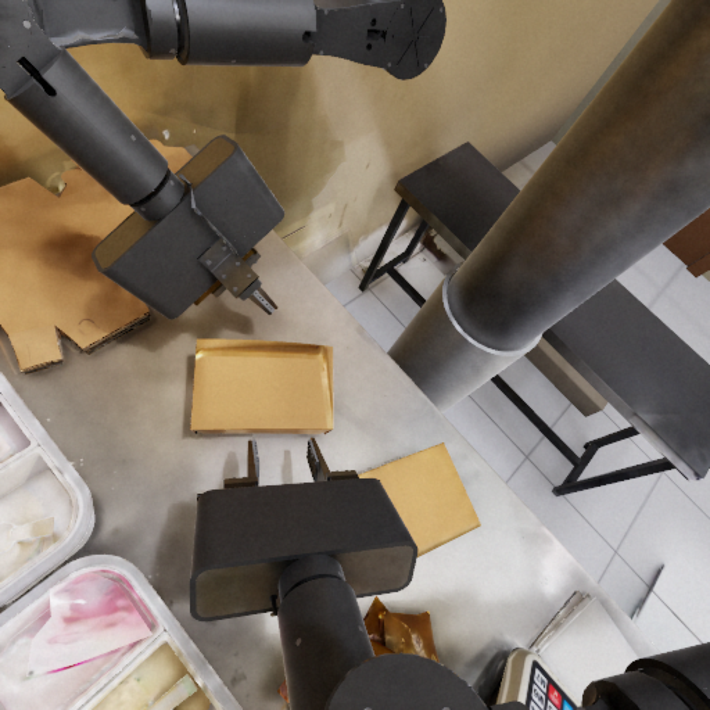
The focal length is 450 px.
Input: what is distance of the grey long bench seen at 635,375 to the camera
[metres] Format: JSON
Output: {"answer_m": 1.159}
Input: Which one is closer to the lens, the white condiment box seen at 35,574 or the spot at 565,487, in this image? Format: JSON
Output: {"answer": "white condiment box seen at 35,574"}
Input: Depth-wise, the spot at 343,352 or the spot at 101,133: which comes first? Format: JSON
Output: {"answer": "spot at 101,133"}
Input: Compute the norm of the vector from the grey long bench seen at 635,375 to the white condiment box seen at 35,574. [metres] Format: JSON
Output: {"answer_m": 1.267}
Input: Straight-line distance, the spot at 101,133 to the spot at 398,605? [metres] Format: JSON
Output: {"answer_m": 0.482}
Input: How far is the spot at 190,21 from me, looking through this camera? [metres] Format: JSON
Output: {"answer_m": 0.315}
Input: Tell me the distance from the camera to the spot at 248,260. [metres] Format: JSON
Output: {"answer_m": 0.414}
